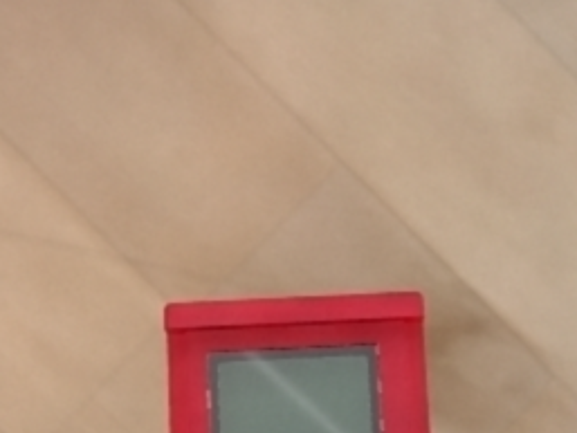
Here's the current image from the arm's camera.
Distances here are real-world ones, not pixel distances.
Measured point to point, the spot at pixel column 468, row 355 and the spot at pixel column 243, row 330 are 0.15 meters apart.
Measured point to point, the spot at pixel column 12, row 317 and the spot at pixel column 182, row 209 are 0.04 meters apart.
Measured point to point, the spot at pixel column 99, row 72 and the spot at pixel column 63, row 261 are 0.04 meters apart.
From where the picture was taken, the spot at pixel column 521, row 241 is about 0.34 meters away.
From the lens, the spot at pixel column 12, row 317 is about 0.34 meters away.
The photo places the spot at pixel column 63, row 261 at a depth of 0.34 meters.
